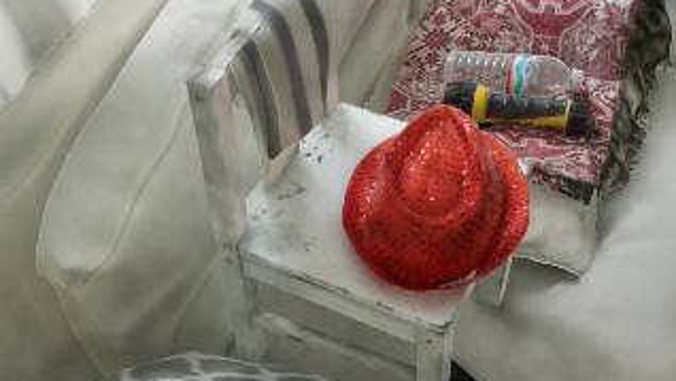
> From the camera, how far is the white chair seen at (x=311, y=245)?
roughly 1.10 m
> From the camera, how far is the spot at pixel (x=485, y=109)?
roughly 1.39 m
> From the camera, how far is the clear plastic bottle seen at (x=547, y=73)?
roughly 1.39 m
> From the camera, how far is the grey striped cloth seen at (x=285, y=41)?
roughly 1.01 m
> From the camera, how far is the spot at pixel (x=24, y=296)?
roughly 1.26 m
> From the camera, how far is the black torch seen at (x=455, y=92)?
roughly 1.39 m
